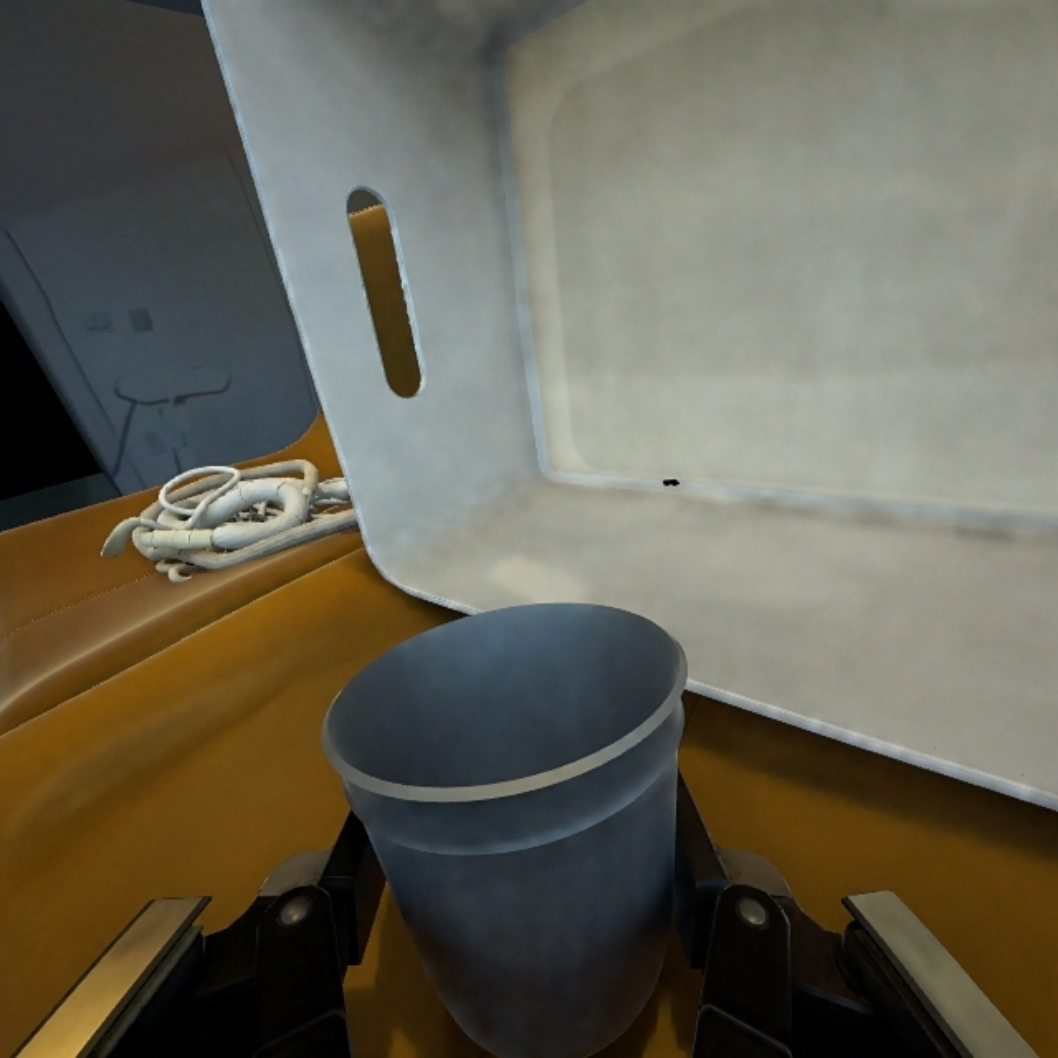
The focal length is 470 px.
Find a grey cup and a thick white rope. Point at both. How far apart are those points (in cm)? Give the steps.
Grey cup: pixel (546, 901), depth ≈ 7.6 cm
Thick white rope: pixel (227, 505), depth ≈ 42.2 cm
Difference in the image plane ≈ 28.6 cm
Depth difference = 42.2 − 7.6 = 34.6 cm
Distance = √(difference in the image plane² + depth difference²) = √(28.6² + 34.6²) = 44.9 cm
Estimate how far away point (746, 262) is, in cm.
24.0
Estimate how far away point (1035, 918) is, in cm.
11.1
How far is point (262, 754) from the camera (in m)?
0.177
